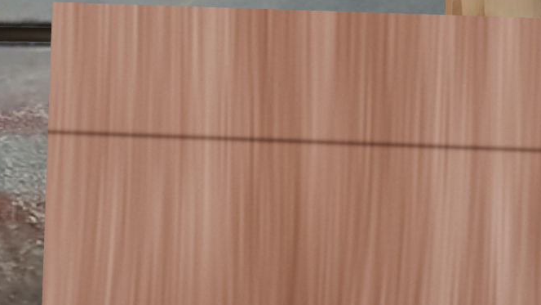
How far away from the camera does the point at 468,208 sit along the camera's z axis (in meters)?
0.090

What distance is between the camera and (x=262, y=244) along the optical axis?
92 mm

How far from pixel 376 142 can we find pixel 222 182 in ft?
0.080

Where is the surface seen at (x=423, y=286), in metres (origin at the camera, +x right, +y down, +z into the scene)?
(0.023, 0.020, 0.091)

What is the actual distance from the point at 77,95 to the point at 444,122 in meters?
0.056

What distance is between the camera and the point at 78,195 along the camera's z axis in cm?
9.3

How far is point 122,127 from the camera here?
0.303ft

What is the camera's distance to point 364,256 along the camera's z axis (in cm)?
9.1

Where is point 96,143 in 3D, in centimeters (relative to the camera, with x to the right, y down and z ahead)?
(-2.7, -0.1, 9.3)

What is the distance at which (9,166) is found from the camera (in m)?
0.328

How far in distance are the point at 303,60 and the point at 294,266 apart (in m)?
0.032

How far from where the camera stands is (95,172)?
9.3 cm

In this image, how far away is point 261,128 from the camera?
91mm

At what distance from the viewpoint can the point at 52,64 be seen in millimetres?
93

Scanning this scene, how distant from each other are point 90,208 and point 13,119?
26.2 cm

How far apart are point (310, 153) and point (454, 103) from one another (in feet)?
0.076

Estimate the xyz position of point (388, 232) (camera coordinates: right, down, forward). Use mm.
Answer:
(18, 12, 91)
